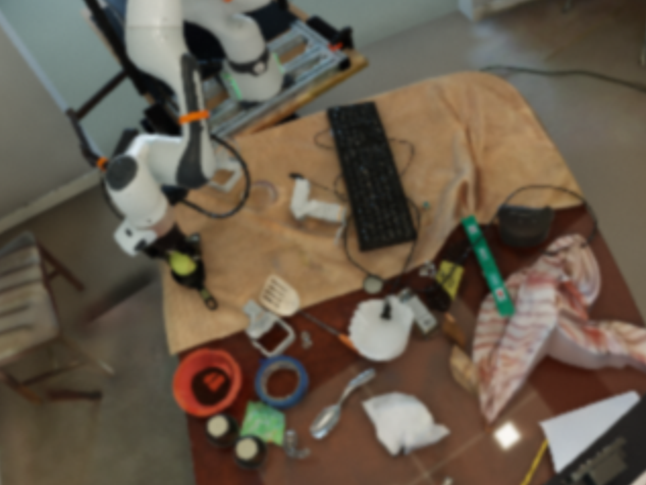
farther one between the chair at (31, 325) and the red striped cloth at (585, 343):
chair
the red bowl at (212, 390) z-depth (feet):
3.9
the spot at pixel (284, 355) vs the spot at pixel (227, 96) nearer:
spot at pixel (284, 355)
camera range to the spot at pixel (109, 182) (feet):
3.3
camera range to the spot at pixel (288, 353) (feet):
4.0
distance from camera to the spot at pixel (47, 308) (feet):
5.9
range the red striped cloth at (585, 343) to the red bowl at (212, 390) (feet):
2.5
